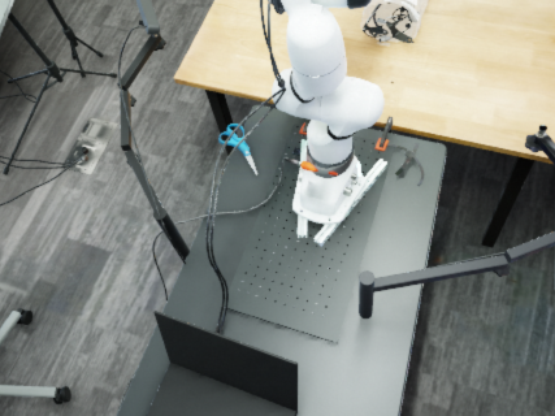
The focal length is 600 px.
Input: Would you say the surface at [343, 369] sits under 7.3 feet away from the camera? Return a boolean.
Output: True
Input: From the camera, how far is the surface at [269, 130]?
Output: 5.9 feet.
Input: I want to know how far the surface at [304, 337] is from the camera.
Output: 4.9 feet.
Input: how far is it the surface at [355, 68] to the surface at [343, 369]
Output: 3.1 feet.
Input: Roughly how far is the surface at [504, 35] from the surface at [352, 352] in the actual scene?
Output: 3.6 feet.
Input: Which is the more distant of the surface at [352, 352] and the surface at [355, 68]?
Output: The surface at [355, 68].
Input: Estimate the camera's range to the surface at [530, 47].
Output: 6.0 feet.
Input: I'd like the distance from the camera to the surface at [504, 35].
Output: 6.1 feet.
